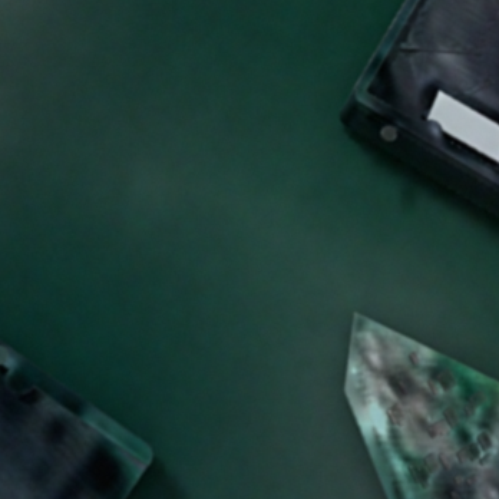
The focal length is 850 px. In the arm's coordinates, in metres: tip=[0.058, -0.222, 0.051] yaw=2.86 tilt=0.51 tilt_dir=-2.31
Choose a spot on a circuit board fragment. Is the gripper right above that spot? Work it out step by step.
Circuit board fragment: at (472, 483)
Where the gripper would land: (212, 391)
Offset right in the picture ~ 0.081 m
Offset up in the picture ~ -0.028 m
Picture right, in the arm's axes = (cos(yaw), sin(yaw)) = (cos(2.86), sin(2.86)) = (-0.961, 0.278)
Picture up, in the arm's axes = (-sin(yaw), cos(yaw)) = (-0.278, -0.961)
Move = offset right * picture right + offset up * picture up = 0.081 * (-0.961, 0.278) + (-0.028) * (-0.278, -0.961) = (-0.070, 0.049) m
Goal = tip + move = (0.058, -0.222) + (-0.070, 0.049) = (-0.012, -0.173) m
Distance to move = sqrt((-0.070)**2 + 0.049**2) = 0.085 m
Lined up (within 0.02 m)? 0.085 >= 0.02, so no
